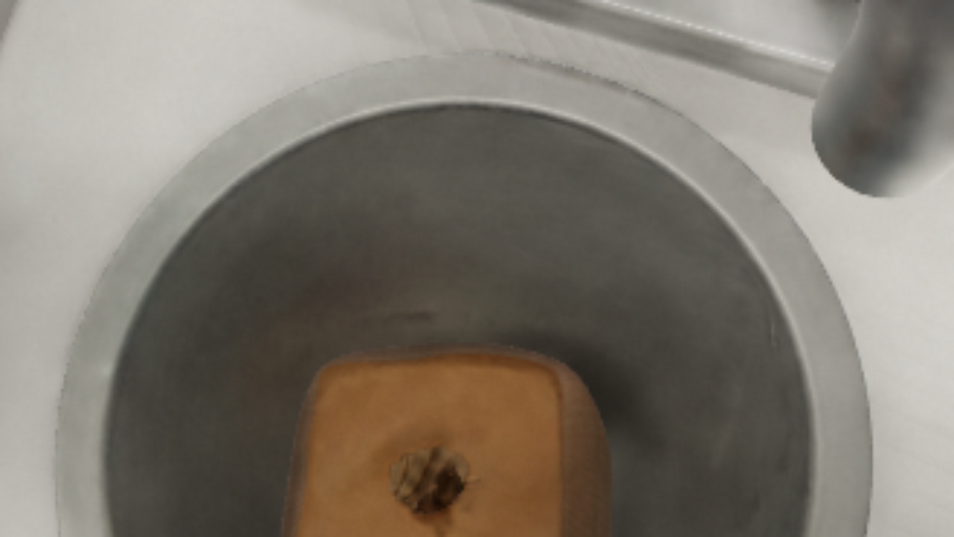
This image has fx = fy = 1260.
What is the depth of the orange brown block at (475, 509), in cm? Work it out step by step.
Real size ≈ 7.0 cm
Edge pixels: (284, 509), (611, 509)
Size in pixels = 611 - 284 = 327 px
Distance from the camera = focal length * real size / size in pixels = 1260 * 7.0 / 327 = 27.0 cm
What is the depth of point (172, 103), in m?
0.27
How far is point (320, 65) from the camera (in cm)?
27.1
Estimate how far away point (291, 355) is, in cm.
30.9
